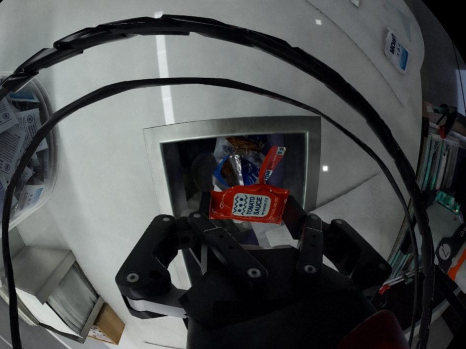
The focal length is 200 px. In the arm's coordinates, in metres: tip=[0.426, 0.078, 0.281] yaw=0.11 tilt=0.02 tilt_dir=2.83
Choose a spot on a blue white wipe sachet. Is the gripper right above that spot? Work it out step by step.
Blue white wipe sachet: pixel (387, 55)
Where the gripper would land: (232, 154)
Offset right in the picture ≈ 0.176 m
Offset up in the picture ≈ 0.186 m
Picture right, in the arm's axes = (cos(yaw), sin(yaw)) = (cos(0.11), sin(0.11)) = (0.994, 0.110)
Picture up, in the arm's axes = (-sin(yaw), cos(yaw)) = (-0.110, 0.994)
Move = offset right × picture right + offset up × picture up = 0.176 × (0.994, 0.110) + 0.186 × (-0.110, 0.994) = (0.154, 0.204) m
Target = tip + move = (0.426, 0.078) + (0.154, 0.204) = (0.580, 0.282) m
Length of the move = √(0.154² + 0.204²) = 0.256 m
Lined up (within 0.02 m)? 0.256 ≥ 0.02, so no
